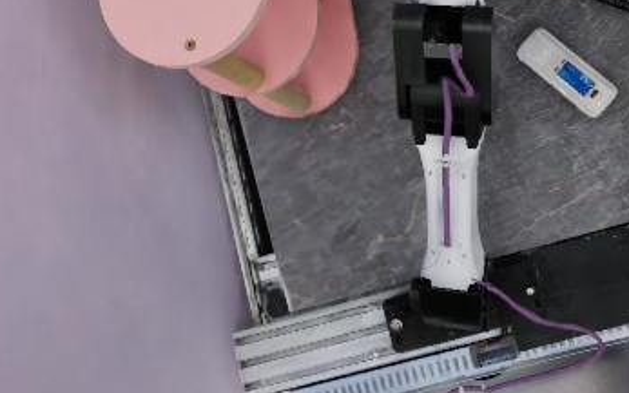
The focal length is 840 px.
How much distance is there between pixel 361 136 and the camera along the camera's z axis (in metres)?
1.133

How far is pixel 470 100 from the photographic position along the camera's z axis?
767 millimetres

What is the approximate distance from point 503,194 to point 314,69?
30.0 cm

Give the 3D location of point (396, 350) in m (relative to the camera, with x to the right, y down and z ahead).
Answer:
(0.104, 0.192, 1.074)

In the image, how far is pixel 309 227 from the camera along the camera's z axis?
114.9 centimetres

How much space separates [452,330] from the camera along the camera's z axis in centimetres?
99.7

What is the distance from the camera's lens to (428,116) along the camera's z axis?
0.795 meters

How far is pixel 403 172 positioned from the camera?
1113mm

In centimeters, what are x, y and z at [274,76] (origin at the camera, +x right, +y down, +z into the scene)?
(-4.5, -13.8, 96.6)

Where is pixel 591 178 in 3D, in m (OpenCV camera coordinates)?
(0.349, -0.023, 1.040)

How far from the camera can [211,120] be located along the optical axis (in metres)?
1.244

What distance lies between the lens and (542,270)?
1.051 meters

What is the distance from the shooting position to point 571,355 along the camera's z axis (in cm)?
103.4
